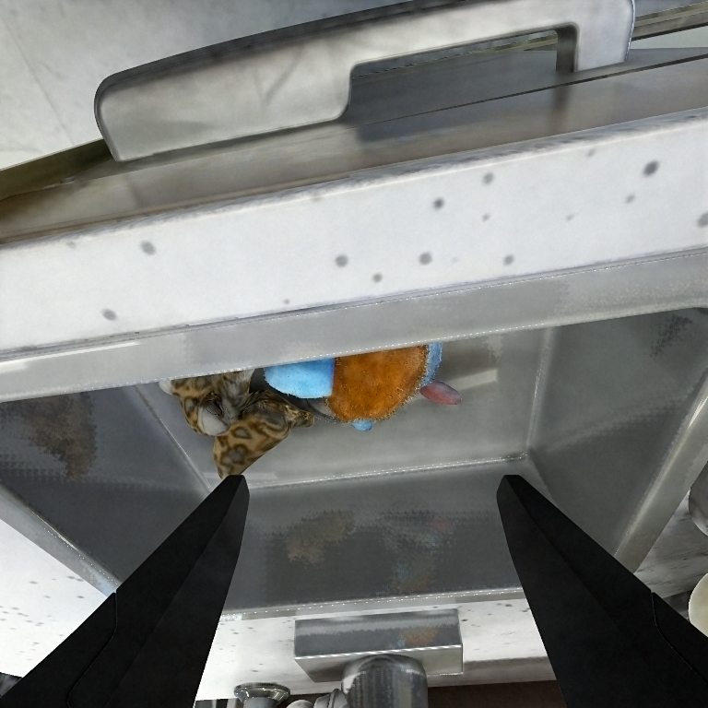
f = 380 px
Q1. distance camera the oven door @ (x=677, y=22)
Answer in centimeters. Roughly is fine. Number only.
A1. 40

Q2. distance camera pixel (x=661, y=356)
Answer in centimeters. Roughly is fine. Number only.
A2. 12

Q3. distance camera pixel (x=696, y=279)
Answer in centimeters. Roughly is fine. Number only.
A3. 9

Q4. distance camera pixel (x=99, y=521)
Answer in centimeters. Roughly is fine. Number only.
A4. 17

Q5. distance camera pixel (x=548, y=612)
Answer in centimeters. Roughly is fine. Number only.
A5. 8

